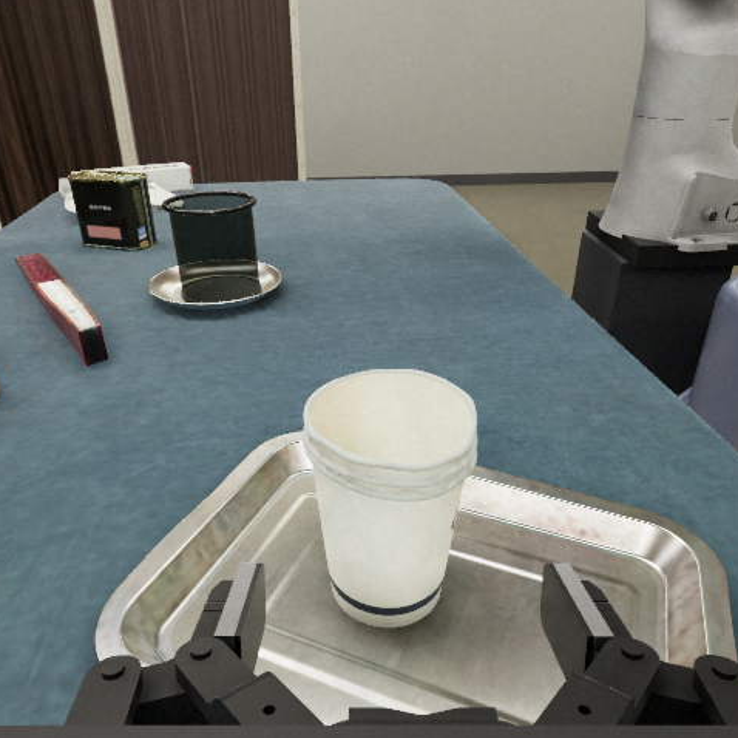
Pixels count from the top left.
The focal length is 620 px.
Query: Estimate the camera's range to the silver saucer seen at column 161, row 286. Reply in plain English.
Result: Roughly 66.2 centimeters.
Query: The white paper cup seen at column 402, row 575 and the dark cylindrical container seen at column 213, row 220: distance? Reply in plain English.
Result: Roughly 42.4 centimeters.
Query: Measure how far the surface at column 298, row 144 and the silver saucer seen at column 161, row 286 are from each other. Reply in plain English.
Result: Around 124.8 centimeters, point to point.
Query: How far from the surface at column 649, row 530 is the surface at column 420, row 539? Reply in plain English.
Result: 14.5 centimeters or so.
Query: i need the depth for the white paper cup seen at column 402, row 575
Reply in plain English.
Result: 26.2 centimeters from the camera.
Query: In this picture, how far from the camera is the dark cylindrical container seen at column 213, row 220? Reply in plain English.
Result: It's roughly 58.2 centimeters from the lens.
